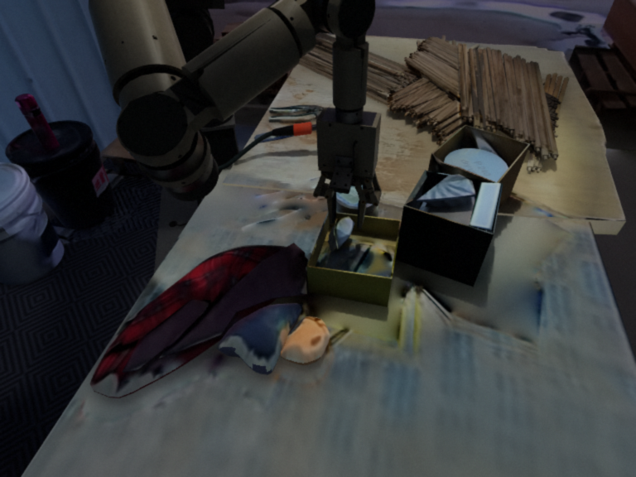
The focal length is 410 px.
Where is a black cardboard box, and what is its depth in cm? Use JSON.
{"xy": [423, 230], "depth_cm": 64.4}
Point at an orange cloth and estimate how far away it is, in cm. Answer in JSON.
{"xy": [296, 343], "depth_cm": 58.1}
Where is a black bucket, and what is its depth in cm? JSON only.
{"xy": [87, 205], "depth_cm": 182.3}
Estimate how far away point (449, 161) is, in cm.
77.2
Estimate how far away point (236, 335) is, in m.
0.581
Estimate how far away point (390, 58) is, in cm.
129.0
